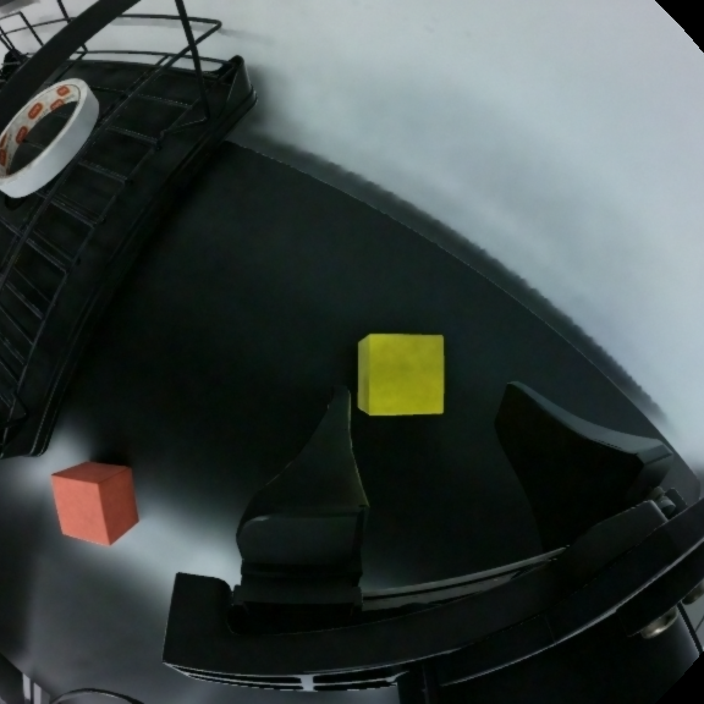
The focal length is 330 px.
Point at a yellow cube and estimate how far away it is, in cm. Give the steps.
Pixel: (388, 369)
Edge pixels: (400, 333), (400, 414)
Span in the image = 414 − 333 = 81 px
Physical span ≈ 3.4 cm
Depth = focal length × physical span / span in the image = 330 × 3.4 / 81 = 13.9 cm
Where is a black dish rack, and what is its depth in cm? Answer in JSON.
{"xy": [127, 188], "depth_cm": 16.2}
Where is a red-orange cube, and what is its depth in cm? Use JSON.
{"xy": [80, 488], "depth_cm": 12.3}
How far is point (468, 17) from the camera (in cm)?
8.2
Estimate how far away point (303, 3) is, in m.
0.106
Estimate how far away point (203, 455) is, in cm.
16.4
